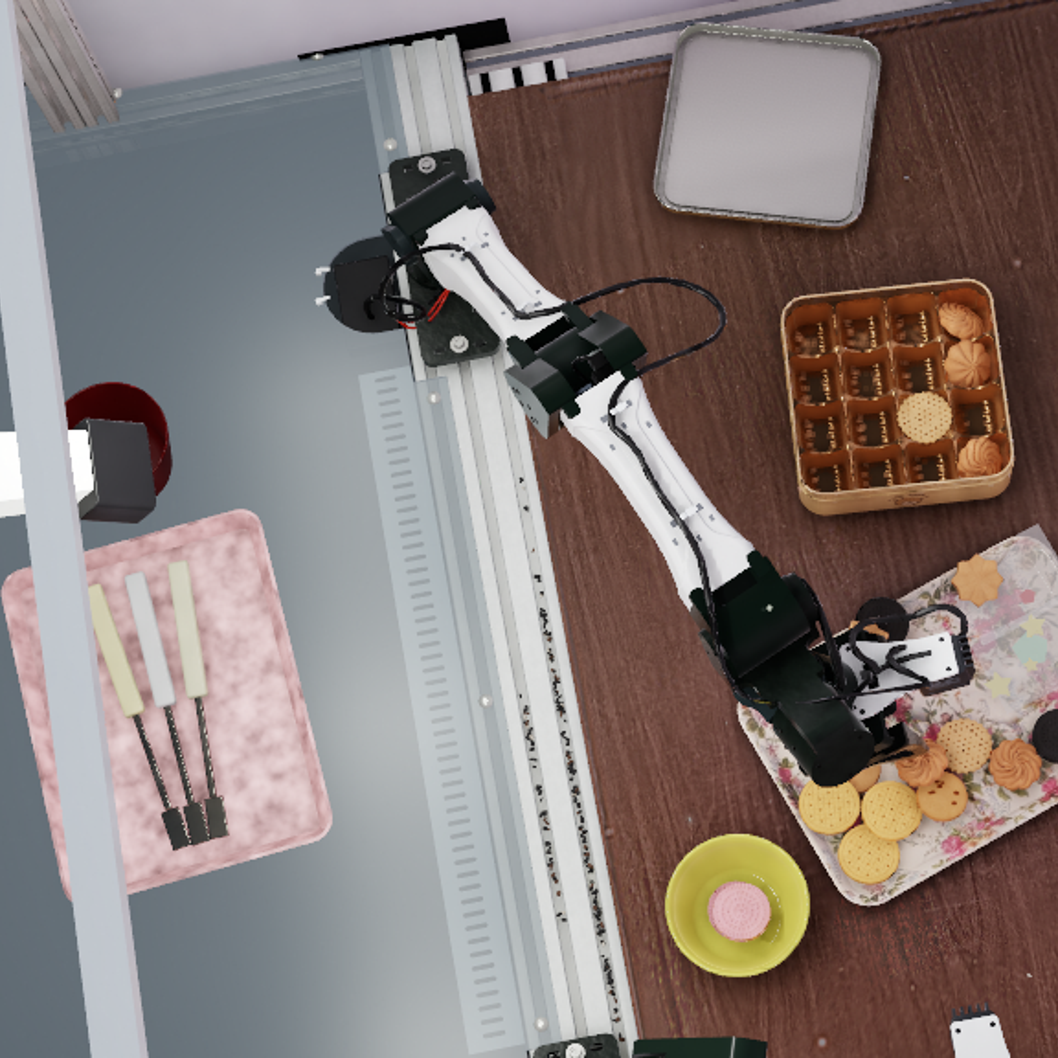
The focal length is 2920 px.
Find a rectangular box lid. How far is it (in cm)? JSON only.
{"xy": [748, 94], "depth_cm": 264.3}
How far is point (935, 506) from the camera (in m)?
2.517
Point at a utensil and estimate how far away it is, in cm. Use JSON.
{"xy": [197, 684], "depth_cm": 247.5}
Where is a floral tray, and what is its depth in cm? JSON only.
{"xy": [989, 814], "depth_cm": 242.6}
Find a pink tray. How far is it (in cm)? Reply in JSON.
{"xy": [239, 643], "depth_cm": 249.5}
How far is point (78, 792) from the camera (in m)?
1.614
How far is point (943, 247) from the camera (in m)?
2.593
